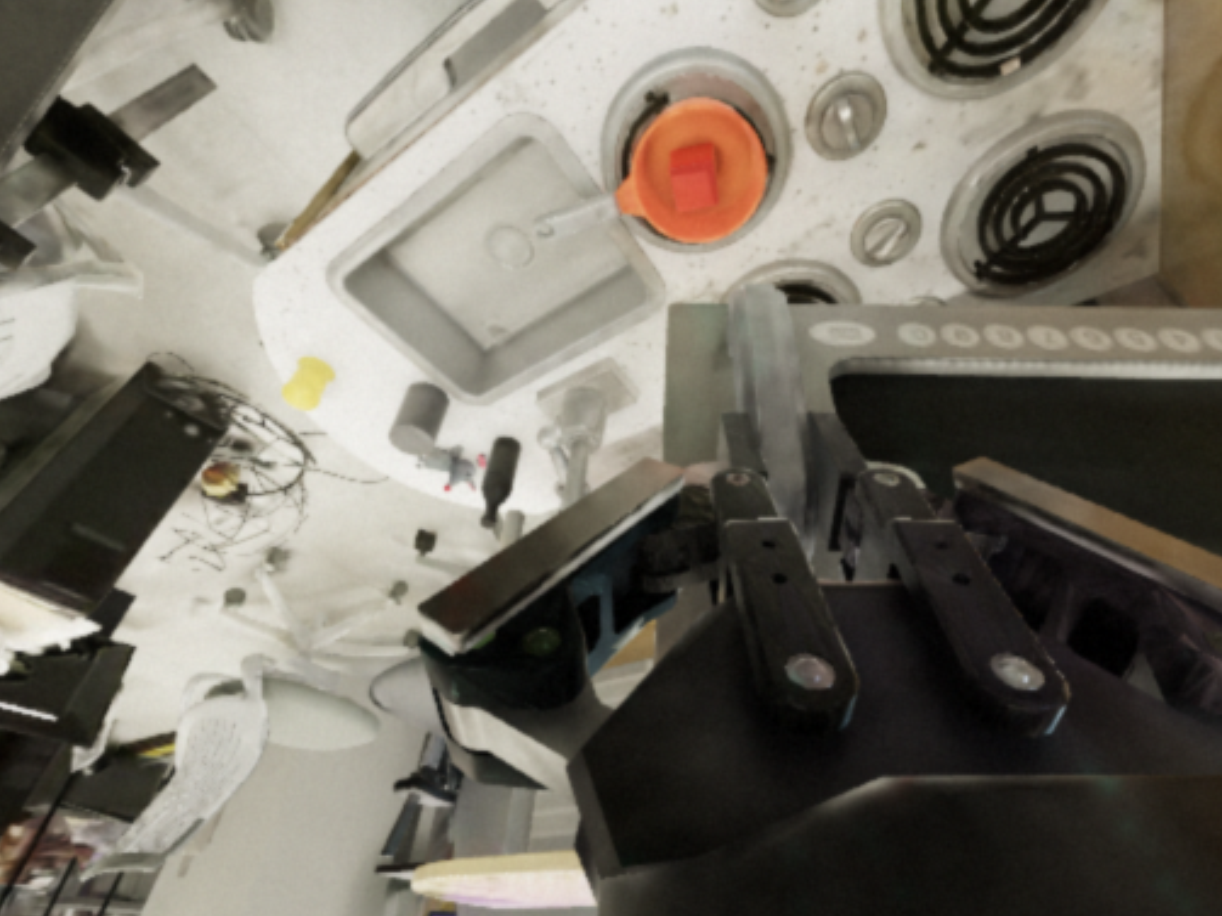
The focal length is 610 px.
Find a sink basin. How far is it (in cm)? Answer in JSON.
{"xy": [455, 266], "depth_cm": 58.2}
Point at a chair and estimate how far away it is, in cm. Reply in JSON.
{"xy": [258, 696], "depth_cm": 168.6}
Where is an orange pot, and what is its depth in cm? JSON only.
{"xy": [734, 154], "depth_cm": 41.4}
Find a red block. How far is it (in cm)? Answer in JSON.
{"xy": [686, 176], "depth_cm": 39.8}
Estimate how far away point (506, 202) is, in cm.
53.3
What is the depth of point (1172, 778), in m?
0.042
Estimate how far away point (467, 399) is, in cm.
62.2
